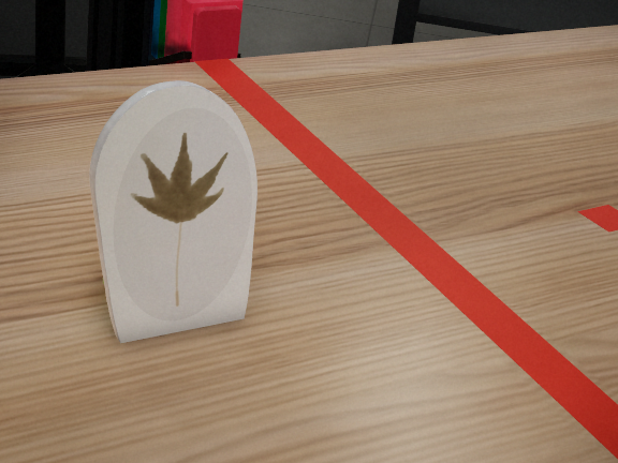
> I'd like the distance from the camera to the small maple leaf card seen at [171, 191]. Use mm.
383 millimetres
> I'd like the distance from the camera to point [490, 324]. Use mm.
440 millimetres
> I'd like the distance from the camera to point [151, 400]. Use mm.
377 millimetres
